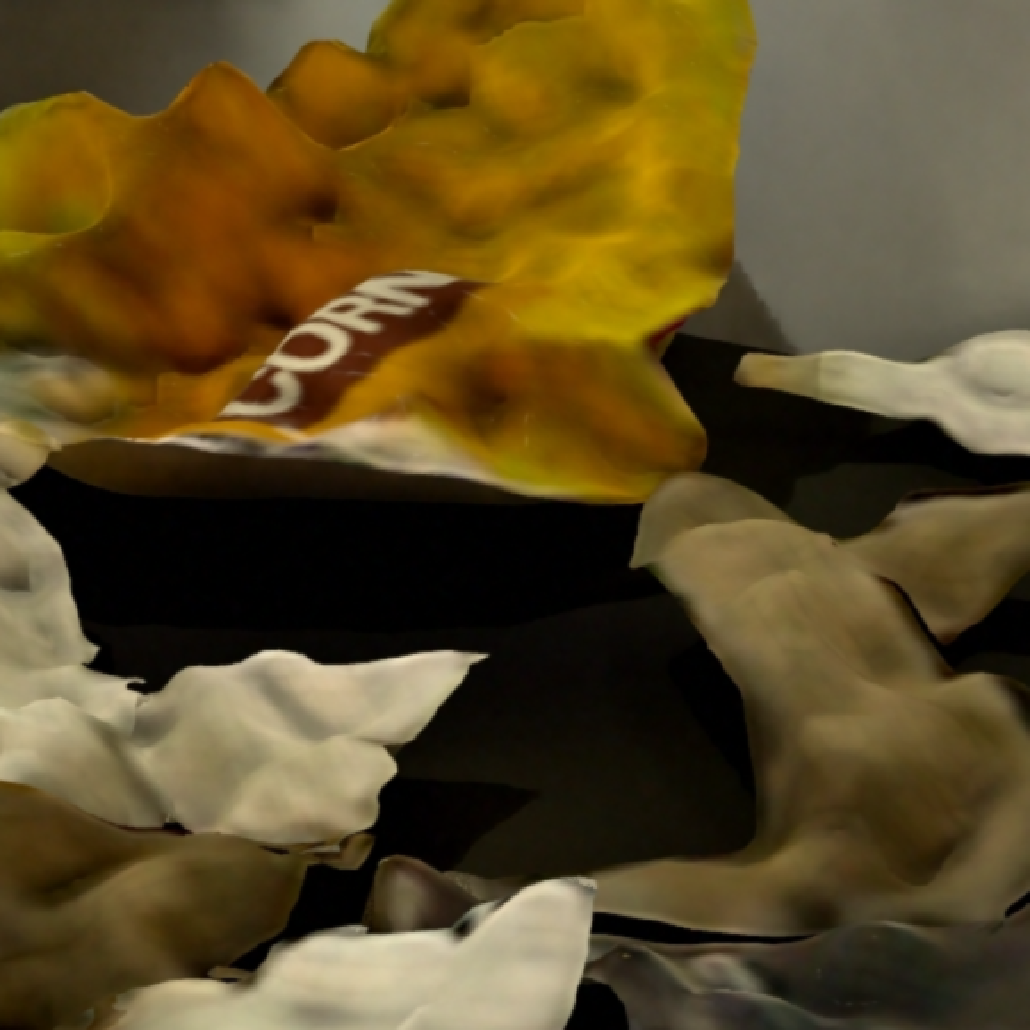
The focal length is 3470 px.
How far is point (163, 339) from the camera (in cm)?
47.5
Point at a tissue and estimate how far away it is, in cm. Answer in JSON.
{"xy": [993, 403], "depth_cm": 49.5}
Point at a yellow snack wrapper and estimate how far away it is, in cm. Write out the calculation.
Pixel: (506, 250)
Opposite edges: (295, 53), (295, 497)
Apparent span = 497 - 53 = 444 px
Real span: about 6.0 cm
Distance from the camera = focal length * real span / apparent span = 3470 * 6.0 / 444 = 46.9 cm
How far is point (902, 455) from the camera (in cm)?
48.7
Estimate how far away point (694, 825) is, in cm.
38.9
